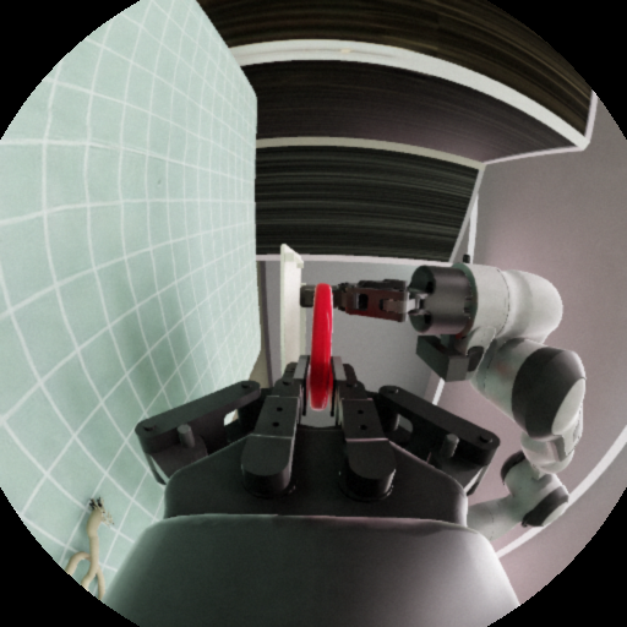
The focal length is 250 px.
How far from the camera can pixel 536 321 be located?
0.678 feet

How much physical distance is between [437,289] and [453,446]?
177 millimetres

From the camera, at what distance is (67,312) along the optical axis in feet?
0.347

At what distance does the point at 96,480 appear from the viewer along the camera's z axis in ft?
0.342

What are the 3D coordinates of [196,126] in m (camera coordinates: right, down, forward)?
(-0.156, -0.249, 0.237)

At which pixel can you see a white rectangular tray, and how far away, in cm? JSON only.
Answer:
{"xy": [287, 254], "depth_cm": 15.1}

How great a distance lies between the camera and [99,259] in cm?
13.4

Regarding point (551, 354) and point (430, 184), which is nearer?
point (551, 354)

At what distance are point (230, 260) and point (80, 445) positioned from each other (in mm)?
384

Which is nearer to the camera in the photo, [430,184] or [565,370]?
[565,370]

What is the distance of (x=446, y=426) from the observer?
0.073 meters

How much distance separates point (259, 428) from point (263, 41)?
68.4 centimetres

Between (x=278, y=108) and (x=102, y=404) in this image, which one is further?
(x=278, y=108)

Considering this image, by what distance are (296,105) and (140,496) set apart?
3.209 feet

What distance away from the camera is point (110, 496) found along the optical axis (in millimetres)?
113

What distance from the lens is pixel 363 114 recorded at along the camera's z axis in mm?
645

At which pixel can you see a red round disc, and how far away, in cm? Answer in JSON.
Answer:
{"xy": [317, 369], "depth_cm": 14.2}

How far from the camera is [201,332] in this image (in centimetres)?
32.5

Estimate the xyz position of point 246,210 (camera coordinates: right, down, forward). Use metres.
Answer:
(-0.148, -0.230, 0.502)
